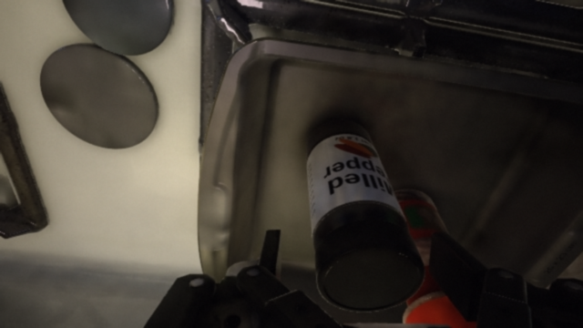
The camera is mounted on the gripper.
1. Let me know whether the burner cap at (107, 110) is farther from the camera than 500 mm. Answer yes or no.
no
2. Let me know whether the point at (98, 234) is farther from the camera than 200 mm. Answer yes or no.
yes
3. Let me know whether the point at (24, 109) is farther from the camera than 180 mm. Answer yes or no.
yes
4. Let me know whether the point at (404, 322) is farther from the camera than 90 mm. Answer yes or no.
yes
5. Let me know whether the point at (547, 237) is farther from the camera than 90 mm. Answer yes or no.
yes
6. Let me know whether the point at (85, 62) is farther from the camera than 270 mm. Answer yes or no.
no
